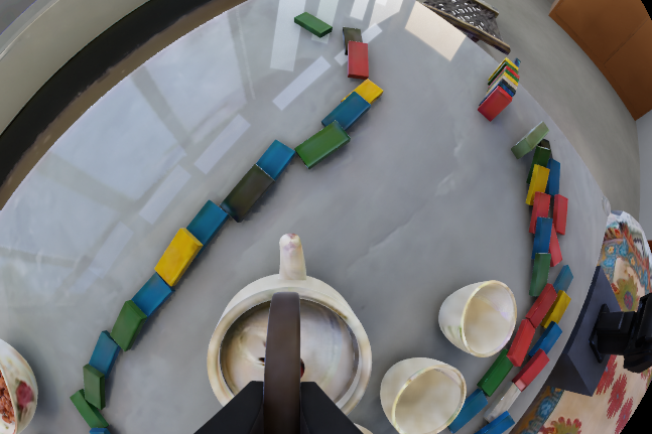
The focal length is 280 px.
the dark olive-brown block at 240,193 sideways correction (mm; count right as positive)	-36
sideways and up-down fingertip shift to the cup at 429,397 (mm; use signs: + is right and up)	+115, -106
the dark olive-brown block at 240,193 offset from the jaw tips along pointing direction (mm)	153
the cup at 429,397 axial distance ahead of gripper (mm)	98
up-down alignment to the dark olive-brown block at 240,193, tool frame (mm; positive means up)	+56
